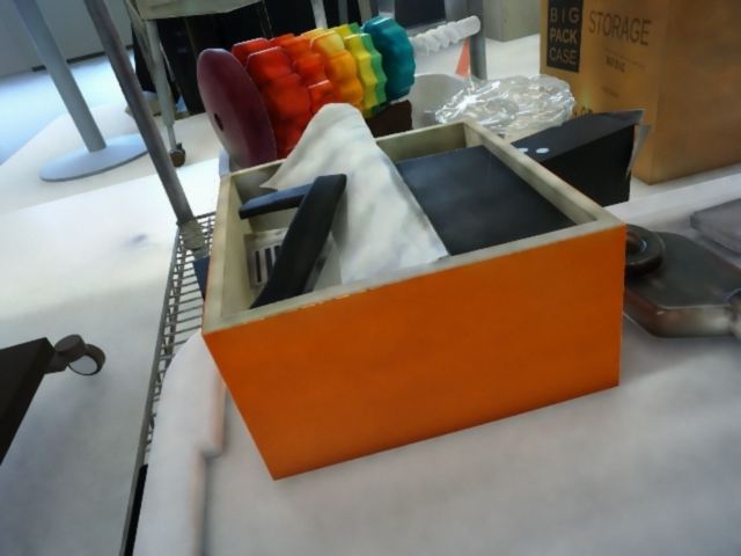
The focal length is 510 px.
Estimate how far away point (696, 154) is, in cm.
86.7
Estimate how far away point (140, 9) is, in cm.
139.2
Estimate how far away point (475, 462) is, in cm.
17.3
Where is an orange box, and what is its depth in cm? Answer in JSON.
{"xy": [362, 244], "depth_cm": 18.9}
